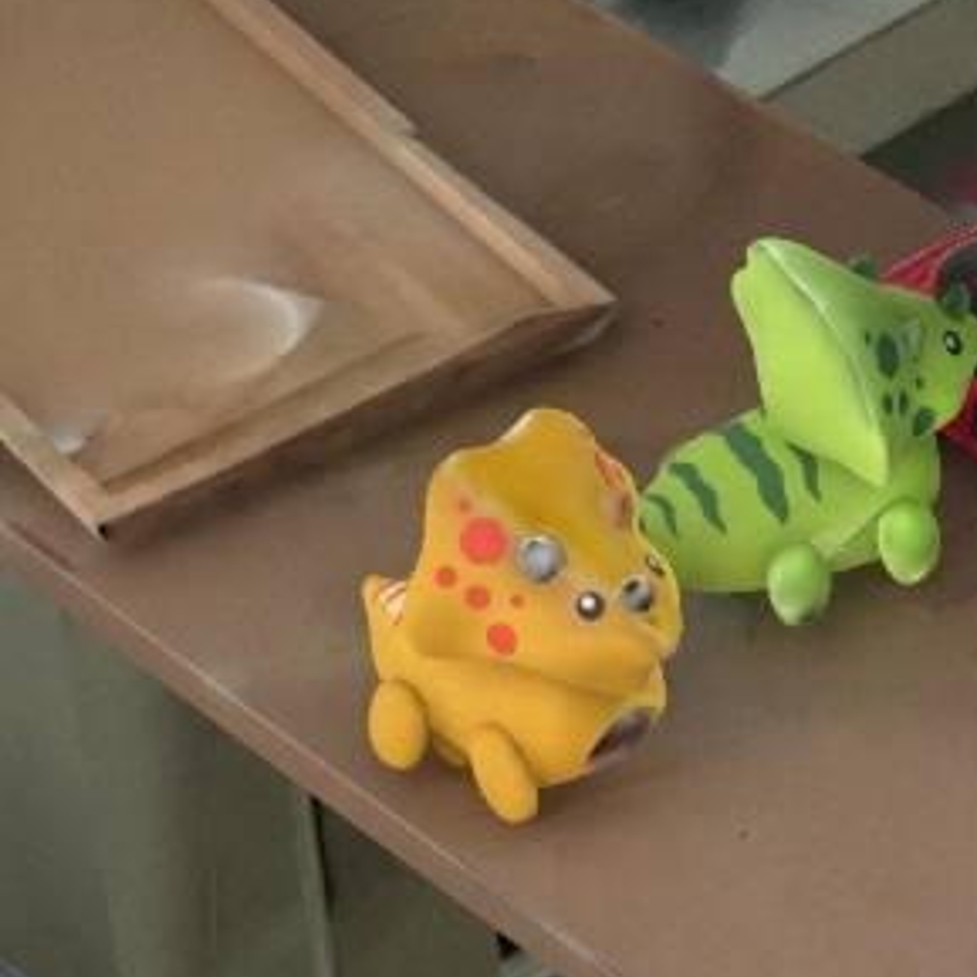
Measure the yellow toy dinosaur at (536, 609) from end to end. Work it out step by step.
Physical size: about 12.4 cm
Edges: (443, 757), (625, 470)
Size in the image = sqrt((625 - 443)^2 + (757 - 470)^2) = 340 px
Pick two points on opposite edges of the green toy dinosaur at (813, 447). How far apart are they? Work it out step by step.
Physical size: about 12.3 cm
Edges: (768, 591), (874, 260)
Size in the image = sqrt((874 - 768)^2 + (591 - 260)^2) = 348 px
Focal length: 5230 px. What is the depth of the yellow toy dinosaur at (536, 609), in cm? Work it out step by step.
Distance = focal length * physical size / size in the image = 5230 * 12.4 / 340 = 190.7 cm
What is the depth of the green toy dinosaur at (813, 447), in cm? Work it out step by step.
Distance = focal length * physical size / size in the image = 5230 * 12.3 / 348 = 184.9 cm
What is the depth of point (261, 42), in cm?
213.1
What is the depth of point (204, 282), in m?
2.016
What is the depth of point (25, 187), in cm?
206.0
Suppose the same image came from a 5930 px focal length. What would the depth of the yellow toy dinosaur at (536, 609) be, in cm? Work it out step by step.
Distance = focal length * physical size / size in the image = 5930 * 12.4 / 340 = 216.3 cm
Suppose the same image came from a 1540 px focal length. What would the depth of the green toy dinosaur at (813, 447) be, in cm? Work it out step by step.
Distance = focal length * physical size / size in the image = 1540 * 12.3 / 348 = 54.4 cm
